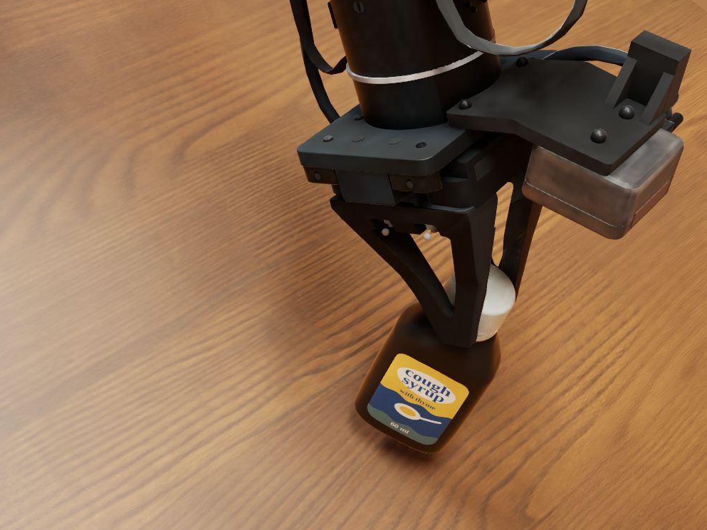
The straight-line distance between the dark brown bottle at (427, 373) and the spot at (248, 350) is 122 mm.
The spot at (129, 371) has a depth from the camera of 601 mm.
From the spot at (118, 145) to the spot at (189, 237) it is 76 mm.
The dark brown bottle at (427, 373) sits 542 mm from the camera.
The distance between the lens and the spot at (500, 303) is 512 mm.
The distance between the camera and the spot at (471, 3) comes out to 443 mm.
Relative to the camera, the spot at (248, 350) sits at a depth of 628 mm.
